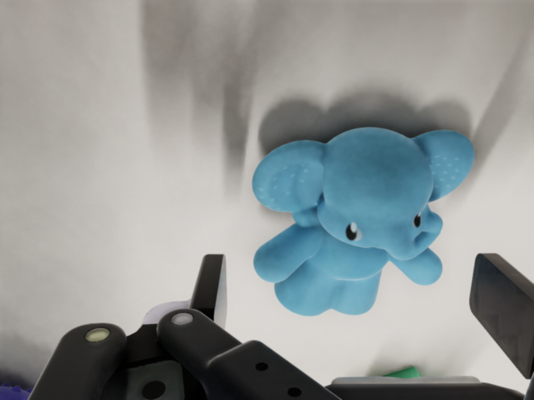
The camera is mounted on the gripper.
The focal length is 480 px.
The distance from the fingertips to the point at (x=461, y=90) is 72mm.
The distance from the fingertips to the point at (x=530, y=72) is 89mm.
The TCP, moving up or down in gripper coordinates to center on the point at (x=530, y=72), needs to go 66mm up.
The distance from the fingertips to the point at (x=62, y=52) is 118mm.
